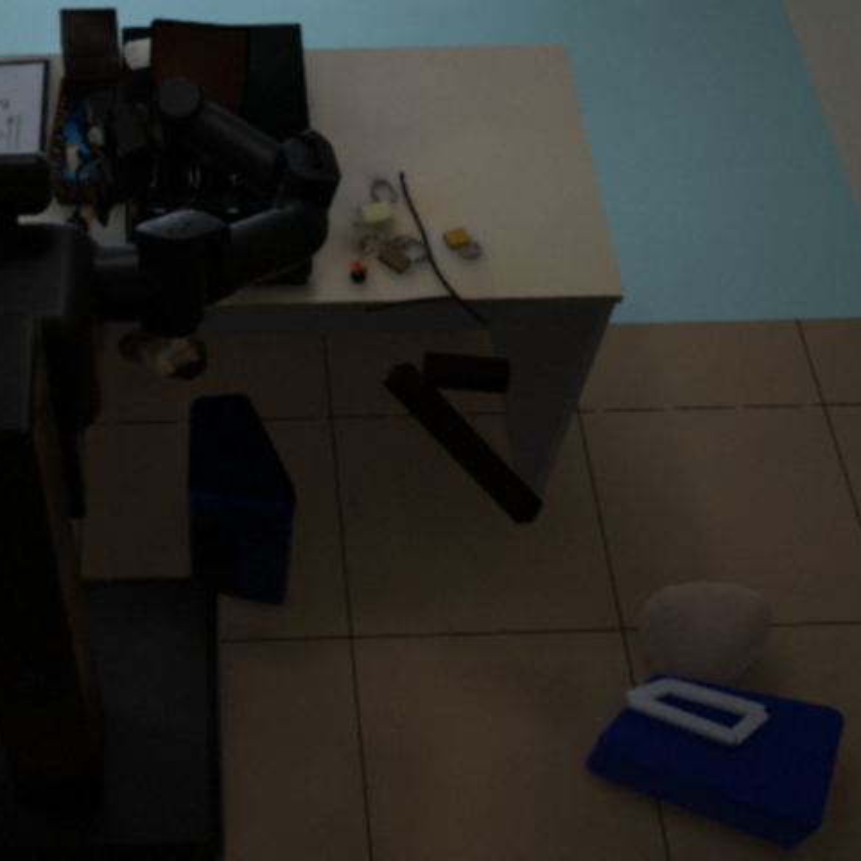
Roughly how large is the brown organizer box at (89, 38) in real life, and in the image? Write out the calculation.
Physical span ~ 12.0 cm
Opposite edges: (89, 9), (91, 76)
Span in pixels = sqrt((91 - 89)**2 + (76 - 9)**2) = 67 px
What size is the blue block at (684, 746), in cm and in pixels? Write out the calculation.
Physical span ~ 41.2 cm
Opposite edges: (606, 727), (830, 783)
Span in pixels = sqrt((830 - 606)**2 + (783 - 727)**2) = 231 px
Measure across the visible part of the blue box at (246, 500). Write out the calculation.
Physical span ~ 20.2 cm
Opposite edges: (188, 500), (295, 500)
Span in pixels = 295 - 188 = 107 px
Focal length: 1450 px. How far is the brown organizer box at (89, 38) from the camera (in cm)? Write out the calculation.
Depth = focal length * physical span / span in pixels = 1450 * 12.0 / 67 = 259.7 cm
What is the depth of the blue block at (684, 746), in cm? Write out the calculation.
Depth = focal length * physical span / span in pixels = 1450 * 41.2 / 231 = 258.6 cm
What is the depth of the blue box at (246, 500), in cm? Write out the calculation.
Depth = focal length * physical span / span in pixels = 1450 * 20.2 / 107 = 273.7 cm
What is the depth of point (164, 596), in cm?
277.5
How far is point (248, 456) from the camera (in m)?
2.729
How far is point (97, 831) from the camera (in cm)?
252.7
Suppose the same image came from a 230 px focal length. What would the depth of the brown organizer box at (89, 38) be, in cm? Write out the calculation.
Depth = focal length * physical span / span in pixels = 230 * 12.0 / 67 = 41.2 cm
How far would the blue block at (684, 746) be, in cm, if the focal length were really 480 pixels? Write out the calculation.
Depth = focal length * physical span / span in pixels = 480 * 41.2 / 231 = 85.6 cm
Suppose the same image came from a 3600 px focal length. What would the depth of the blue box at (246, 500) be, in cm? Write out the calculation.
Depth = focal length * physical span / span in pixels = 3600 * 20.2 / 107 = 679.6 cm
